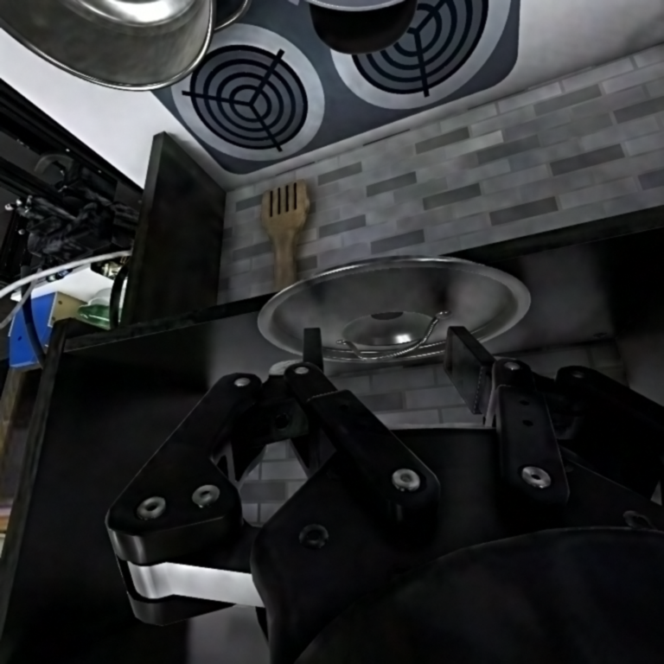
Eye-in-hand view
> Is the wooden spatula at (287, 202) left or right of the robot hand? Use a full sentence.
Relative to the end effector, the wooden spatula at (287, 202) falls on the left.
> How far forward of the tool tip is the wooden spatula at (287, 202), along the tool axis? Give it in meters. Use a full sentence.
Along the gripper's pointing direction, the wooden spatula at (287, 202) lies ahead of the fingertips by 0.209 m.
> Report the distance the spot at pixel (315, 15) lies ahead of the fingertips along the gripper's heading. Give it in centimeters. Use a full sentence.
The remaining forward travel before the fingers are even with the spot at pixel (315, 15) is 6.6 cm.
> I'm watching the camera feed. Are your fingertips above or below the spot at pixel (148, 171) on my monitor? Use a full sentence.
The fingertips appear below the spot at pixel (148, 171) in the photo.
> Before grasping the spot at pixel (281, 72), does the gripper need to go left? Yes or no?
Yes
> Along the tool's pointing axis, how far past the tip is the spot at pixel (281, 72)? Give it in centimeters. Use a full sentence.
The approach-axis offset between the TCP and the spot at pixel (281, 72) is 17.9 cm.
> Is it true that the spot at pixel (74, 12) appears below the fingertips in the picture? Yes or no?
No.
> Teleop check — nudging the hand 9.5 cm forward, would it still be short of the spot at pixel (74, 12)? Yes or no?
Yes
